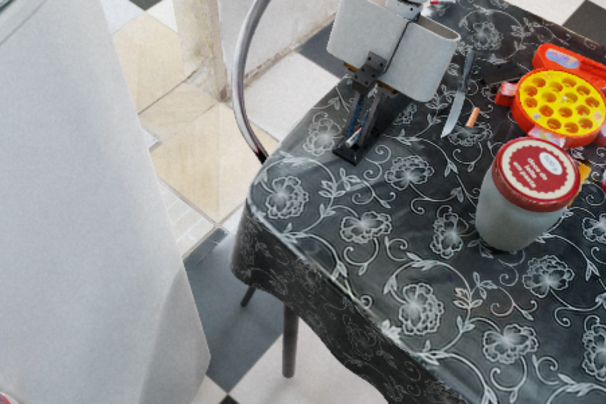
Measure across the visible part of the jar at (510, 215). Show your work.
Actual size ≈ 8.9 cm
Edges: (478, 198), (543, 233)
Apparent size = √((543 − 478)² + (233 − 198)²) = 74 px
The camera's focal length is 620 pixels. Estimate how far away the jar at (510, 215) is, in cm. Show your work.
Depth = focal length × actual size ÷ apparent size = 620 × 8.9 ÷ 74 = 74.6 cm
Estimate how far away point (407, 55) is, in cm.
77.7
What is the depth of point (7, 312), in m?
0.618
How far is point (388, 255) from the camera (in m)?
0.814
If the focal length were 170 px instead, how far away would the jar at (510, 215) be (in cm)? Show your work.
Depth = focal length × actual size ÷ apparent size = 170 × 8.9 ÷ 74 = 20.4 cm
